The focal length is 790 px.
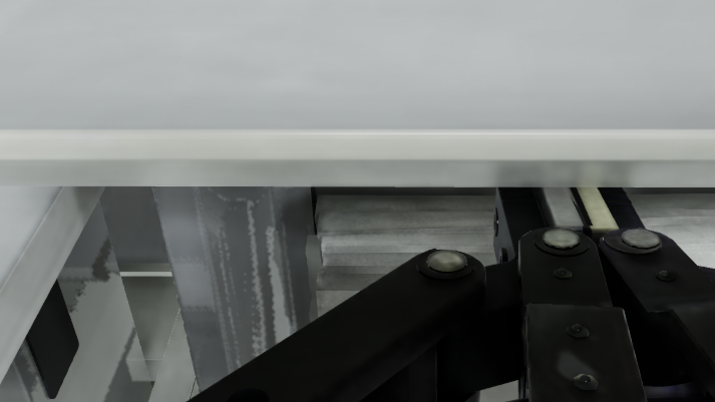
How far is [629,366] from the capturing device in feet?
0.288

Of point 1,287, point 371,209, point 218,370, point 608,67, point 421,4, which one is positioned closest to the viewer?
point 608,67

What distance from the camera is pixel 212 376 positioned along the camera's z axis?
26.0cm

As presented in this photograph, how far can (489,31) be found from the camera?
0.149 m

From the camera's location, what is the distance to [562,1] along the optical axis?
15.9 cm

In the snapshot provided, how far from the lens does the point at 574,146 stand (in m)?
0.122

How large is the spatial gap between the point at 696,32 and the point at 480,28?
0.040 m

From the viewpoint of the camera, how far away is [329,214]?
0.282m

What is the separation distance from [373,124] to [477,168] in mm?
19

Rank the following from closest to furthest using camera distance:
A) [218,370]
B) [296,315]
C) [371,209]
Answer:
[218,370] < [371,209] < [296,315]

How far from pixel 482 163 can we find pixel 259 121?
3.6 cm

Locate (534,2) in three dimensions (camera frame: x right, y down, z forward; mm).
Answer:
(36, -40, 159)

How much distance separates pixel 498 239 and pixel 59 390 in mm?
206

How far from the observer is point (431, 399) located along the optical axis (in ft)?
0.379

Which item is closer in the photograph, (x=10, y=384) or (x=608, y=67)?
(x=608, y=67)

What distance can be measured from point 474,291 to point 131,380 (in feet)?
0.958

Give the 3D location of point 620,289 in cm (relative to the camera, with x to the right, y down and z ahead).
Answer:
(3.8, 1.3, 11.4)

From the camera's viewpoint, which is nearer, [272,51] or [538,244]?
[538,244]

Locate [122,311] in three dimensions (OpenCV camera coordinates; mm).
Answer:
(-104, 49, 357)

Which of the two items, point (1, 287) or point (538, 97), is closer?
point (538, 97)

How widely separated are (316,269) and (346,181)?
0.176 m

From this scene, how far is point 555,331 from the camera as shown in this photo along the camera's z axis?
0.094 m

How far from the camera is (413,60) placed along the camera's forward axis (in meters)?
0.141
